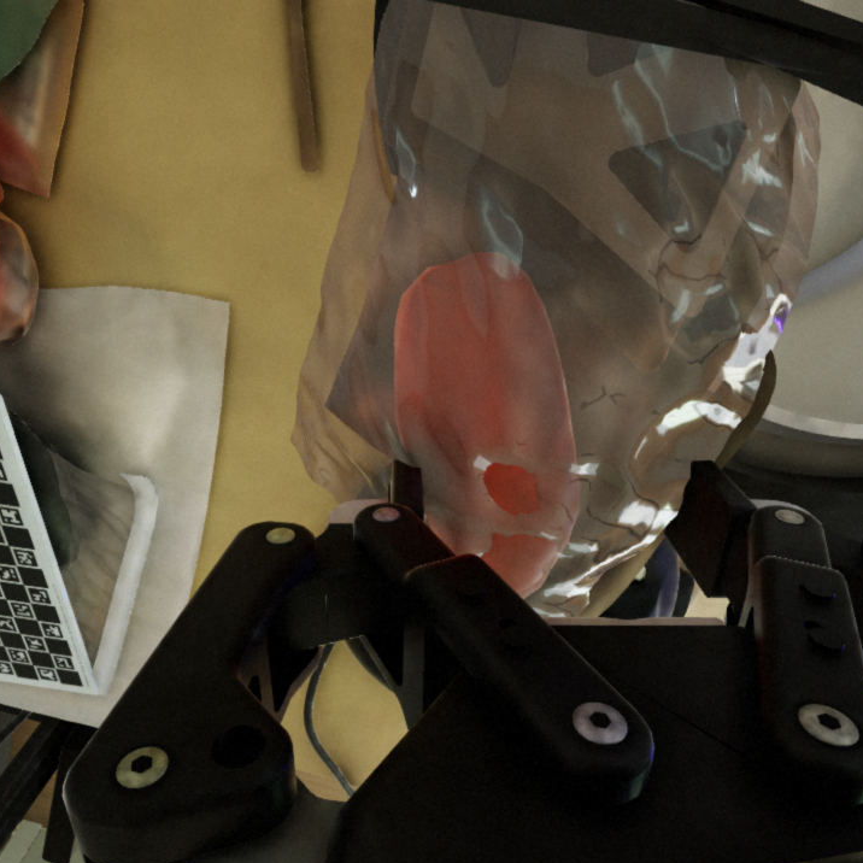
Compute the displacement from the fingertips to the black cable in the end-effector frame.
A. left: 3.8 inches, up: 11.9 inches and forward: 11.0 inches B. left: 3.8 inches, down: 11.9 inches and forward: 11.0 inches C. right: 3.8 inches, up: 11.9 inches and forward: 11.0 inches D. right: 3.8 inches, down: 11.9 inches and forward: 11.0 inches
B. left: 3.8 inches, down: 11.9 inches and forward: 11.0 inches
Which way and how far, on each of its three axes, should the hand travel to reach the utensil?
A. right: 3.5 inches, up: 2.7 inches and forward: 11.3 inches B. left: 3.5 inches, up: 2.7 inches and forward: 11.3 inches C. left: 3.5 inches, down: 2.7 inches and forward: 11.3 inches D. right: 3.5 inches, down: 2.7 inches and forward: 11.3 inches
B. left: 3.5 inches, up: 2.7 inches and forward: 11.3 inches
